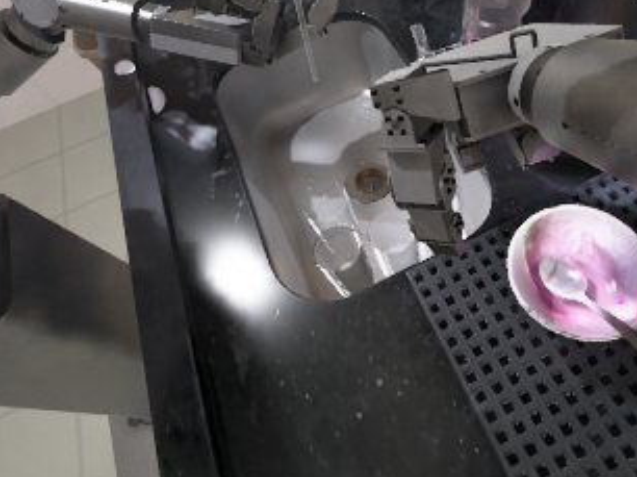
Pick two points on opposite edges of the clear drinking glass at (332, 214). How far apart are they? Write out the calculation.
Actual size ≈ 5.8 cm
Edge pixels: (310, 223), (351, 207)
Apparent size = √((351 − 310)² + (223 − 207)²) = 44 px
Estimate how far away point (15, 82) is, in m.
0.605
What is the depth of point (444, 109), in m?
0.229
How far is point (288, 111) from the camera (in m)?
0.828
